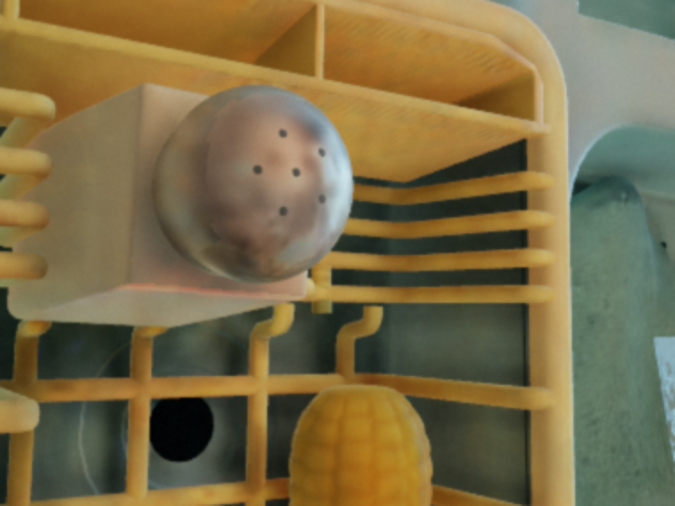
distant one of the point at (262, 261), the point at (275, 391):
point at (275, 391)
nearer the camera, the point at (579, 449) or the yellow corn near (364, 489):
yellow corn near (364, 489)
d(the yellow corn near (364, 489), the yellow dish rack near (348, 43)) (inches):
4
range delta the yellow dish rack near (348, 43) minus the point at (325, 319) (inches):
-2
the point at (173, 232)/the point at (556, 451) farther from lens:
point at (556, 451)
